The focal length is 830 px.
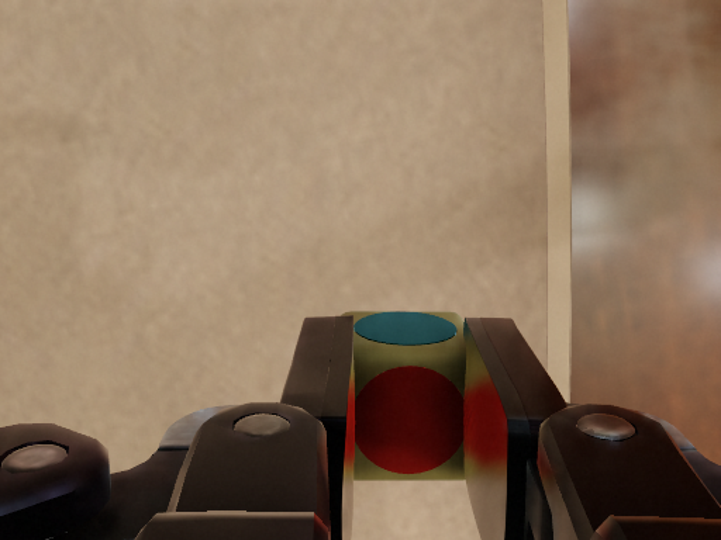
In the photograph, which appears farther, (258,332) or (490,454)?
(258,332)

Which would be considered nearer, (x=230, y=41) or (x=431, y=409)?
(x=431, y=409)

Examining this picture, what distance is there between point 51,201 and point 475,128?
0.126 m

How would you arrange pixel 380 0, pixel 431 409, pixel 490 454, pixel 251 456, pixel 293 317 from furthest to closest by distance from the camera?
1. pixel 293 317
2. pixel 380 0
3. pixel 431 409
4. pixel 490 454
5. pixel 251 456

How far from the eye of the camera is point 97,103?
0.786 ft

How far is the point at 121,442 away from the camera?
0.860 feet

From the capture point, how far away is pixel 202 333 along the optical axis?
0.253 meters

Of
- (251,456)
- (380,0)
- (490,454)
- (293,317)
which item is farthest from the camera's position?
(293,317)

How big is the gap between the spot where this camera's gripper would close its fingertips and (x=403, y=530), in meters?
0.159

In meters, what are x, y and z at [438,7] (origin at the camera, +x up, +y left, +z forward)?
(0.073, -0.022, 0.230)

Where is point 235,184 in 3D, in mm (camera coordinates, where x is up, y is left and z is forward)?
(25, 36, 243)

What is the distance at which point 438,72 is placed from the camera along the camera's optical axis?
0.765 feet

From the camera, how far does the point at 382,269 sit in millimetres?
246

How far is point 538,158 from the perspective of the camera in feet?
0.778

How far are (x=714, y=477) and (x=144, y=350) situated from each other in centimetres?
20.5

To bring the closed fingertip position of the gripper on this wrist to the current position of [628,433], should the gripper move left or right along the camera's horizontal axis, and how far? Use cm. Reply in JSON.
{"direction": "right", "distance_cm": 1.7}

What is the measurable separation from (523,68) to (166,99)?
10.2 centimetres

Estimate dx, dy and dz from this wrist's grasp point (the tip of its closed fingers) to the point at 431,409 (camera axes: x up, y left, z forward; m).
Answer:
(-0.002, -0.003, -0.007)

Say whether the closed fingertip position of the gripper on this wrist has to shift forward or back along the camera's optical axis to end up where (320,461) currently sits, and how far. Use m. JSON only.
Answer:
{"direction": "back", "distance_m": 0.053}

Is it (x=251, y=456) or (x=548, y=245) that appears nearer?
(x=251, y=456)

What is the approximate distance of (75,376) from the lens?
0.258 m

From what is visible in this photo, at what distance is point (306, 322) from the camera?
0.113 metres

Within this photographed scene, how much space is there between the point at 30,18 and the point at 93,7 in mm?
19

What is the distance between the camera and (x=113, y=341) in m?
0.255

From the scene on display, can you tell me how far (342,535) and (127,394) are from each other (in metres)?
0.188

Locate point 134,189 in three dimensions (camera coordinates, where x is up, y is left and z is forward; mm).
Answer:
(24, 67, 244)

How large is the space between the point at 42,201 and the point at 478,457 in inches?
7.41
